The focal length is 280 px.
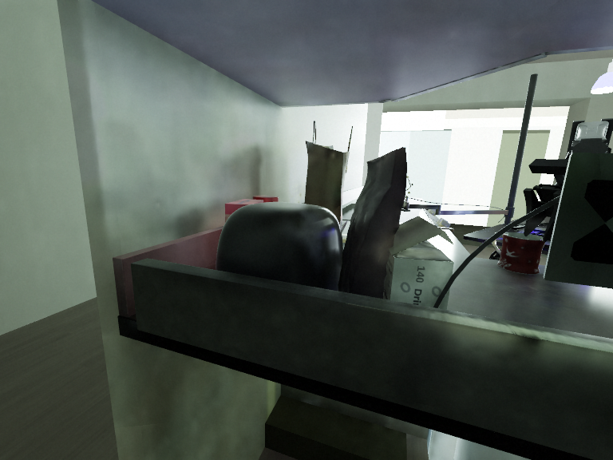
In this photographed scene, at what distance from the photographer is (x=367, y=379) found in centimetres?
31.6

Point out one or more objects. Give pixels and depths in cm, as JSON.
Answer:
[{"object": "dark coffee bag", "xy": [369, 281], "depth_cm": 38.8}, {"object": "brown paper bag", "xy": [326, 163], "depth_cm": 84.1}, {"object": "red mug", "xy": [531, 246], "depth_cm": 70.2}]

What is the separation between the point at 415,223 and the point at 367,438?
1020mm

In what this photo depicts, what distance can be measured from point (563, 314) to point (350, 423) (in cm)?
91.7

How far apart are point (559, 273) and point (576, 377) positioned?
95 mm

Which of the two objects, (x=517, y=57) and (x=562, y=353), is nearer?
(x=562, y=353)

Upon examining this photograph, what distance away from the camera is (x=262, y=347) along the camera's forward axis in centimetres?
35.7

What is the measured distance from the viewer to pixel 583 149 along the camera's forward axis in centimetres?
63.2

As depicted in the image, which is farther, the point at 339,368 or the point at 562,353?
the point at 339,368

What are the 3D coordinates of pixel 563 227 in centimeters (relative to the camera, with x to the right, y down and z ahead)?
(22.0, -0.2, 23.6)

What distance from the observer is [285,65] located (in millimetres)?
580

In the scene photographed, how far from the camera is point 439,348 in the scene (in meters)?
0.282

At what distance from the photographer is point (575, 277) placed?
0.788ft

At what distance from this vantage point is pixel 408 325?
0.289 m

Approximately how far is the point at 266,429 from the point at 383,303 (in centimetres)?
109.8

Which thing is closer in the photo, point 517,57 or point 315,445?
point 517,57

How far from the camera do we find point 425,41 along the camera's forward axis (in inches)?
18.11

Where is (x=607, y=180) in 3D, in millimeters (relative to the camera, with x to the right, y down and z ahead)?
(241, -39, 221)
